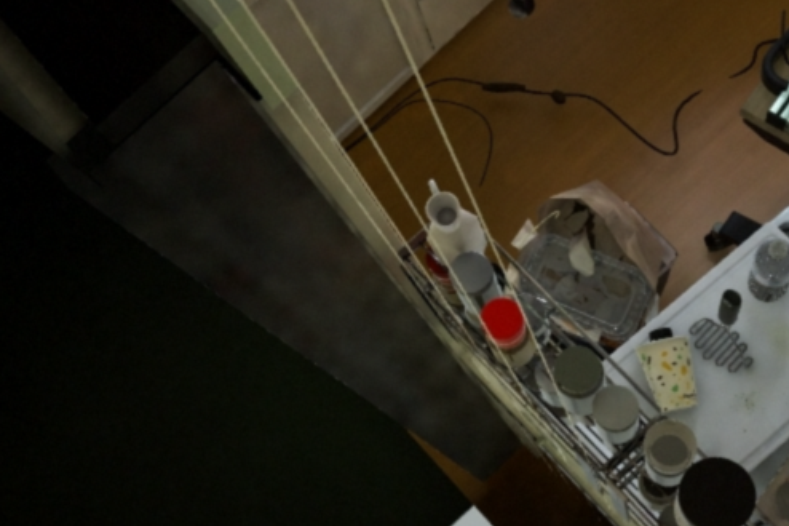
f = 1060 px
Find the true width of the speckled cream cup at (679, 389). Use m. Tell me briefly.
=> Somewhere near 0.07 m.
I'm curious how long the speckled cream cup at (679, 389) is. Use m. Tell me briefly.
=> I'd put the speckled cream cup at (679, 389) at 0.12 m.
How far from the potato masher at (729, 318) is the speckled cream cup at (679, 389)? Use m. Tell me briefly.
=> My estimate is 0.20 m.
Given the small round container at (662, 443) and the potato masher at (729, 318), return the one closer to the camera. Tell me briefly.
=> The small round container is the nearer one.
